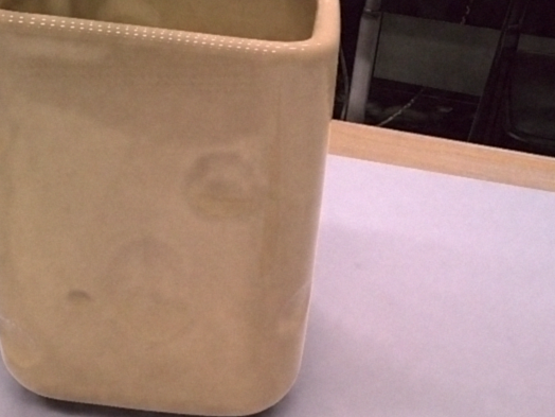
<question>the depth at pixel [279, 409] (centimetres)?</question>
<answer>21.4 centimetres</answer>
<question>Which is closest to the camera between the beige square cup near [157, 151] and pixel [113, 352]?</question>
<answer>the beige square cup near [157, 151]</answer>
<question>Which one is farther, camera-wise: pixel [307, 241] or pixel [320, 262]?</question>
<answer>pixel [320, 262]</answer>
<question>Range to pixel [120, 213] (centimetres)?</question>
<answer>16.4 centimetres</answer>
<question>Could you estimate how far pixel [162, 283] is from the camera (centimetres)?</question>
<answer>17.5 centimetres</answer>
<question>What's the depth of pixel [258, 290] in this frame (centimetres)?</question>
<answer>17.4 centimetres</answer>
<question>Distance of the beige square cup near [157, 151] relative to pixel [258, 290] (centimetres)?</question>
<answer>4.2 centimetres</answer>
